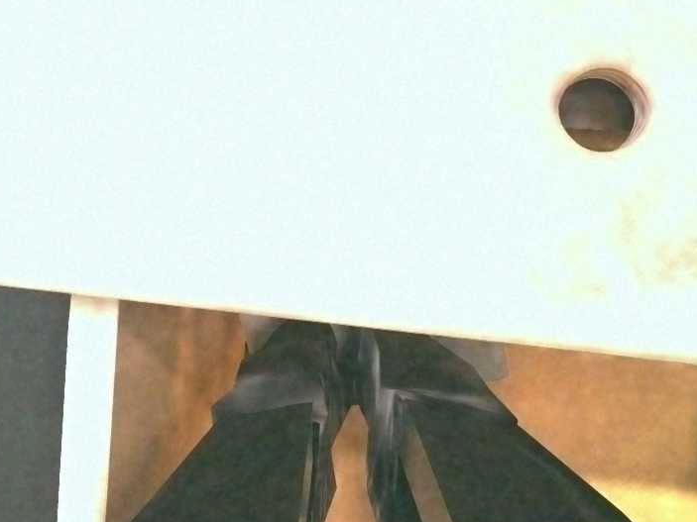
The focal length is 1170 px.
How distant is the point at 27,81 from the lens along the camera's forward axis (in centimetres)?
11.3

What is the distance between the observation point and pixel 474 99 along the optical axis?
11.0 centimetres

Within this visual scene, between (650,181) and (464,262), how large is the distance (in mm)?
18

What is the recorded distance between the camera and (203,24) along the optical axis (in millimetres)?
112

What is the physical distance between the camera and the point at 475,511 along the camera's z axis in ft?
0.388

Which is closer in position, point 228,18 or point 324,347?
point 228,18

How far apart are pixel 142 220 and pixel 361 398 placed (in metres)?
0.062

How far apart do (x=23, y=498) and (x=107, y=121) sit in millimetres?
139

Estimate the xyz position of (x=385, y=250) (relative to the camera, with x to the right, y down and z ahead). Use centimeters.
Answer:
(0.3, -0.1, 11.1)

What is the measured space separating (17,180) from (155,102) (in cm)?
1.6

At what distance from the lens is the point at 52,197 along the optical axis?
0.114 metres

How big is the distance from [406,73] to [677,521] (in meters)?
0.127

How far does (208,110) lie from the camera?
11.2 centimetres

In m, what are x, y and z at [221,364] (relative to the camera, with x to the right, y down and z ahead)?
(-0.021, 0.017, 0.190)

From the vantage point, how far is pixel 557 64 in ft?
0.357

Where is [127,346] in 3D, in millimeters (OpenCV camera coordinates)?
(-25, 10, 131)

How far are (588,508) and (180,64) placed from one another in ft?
0.198

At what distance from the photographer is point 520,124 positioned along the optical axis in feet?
0.359

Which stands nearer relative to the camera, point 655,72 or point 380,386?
point 655,72

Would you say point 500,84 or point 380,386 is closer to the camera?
point 500,84

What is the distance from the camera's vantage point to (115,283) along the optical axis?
114mm
